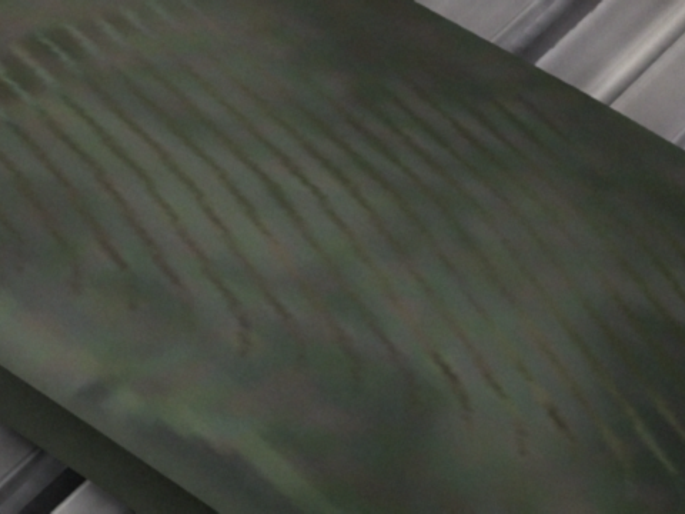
[request] Depth reading at the spot at pixel x=508, y=100 (centimeters)?
[reply] roughly 57.3 cm
[request] Tell me how far it is between the spot at pixel x=59, y=501 and the spot at pixel x=383, y=487. (Unit: centimeters)
[reply] roughly 5.7 cm
[request] Looking at this photo, what's the depth of the spot at pixel x=72, y=19 (centimeters)?
[reply] roughly 56.8 cm
[request] Report the point-to-point distance between the spot at pixel x=508, y=100 and the spot at pixel x=317, y=200. (Unit: centimeters)
[reply] roughly 5.1 cm
